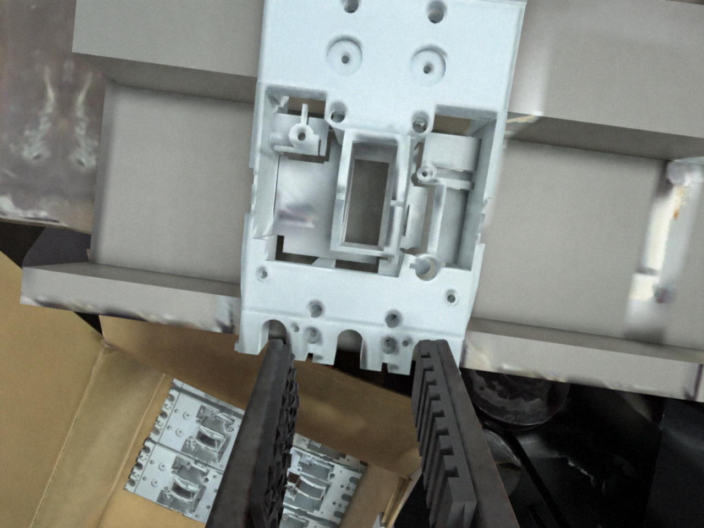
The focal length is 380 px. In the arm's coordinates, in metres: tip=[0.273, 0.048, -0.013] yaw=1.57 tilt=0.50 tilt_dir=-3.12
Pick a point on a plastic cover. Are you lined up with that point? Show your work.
Plastic cover: at (466, 70)
Where the gripper would land: (357, 332)
Gap right in the image ≈ 0.031 m
Gap up in the image ≈ 0.085 m
Image right, in the arm's axes = (cos(yaw), sin(yaw)) = (cos(1.57), sin(1.57)) = (0.001, 1.000)
Image up, in the arm's axes = (-sin(yaw), cos(yaw)) = (-1.000, 0.001)
Move = gap right · image right + gap up · image up = 0.031 · (0.001, 1.000) + 0.085 · (-1.000, 0.001) = (-0.085, 0.031) m
Target = tip + move = (0.273, 0.048) + (-0.085, 0.031) = (0.188, 0.079) m
Distance to move = √((-0.085)² + 0.031²) = 0.090 m
Lined up (within 0.02 m)? 0.090 ≥ 0.02, so no
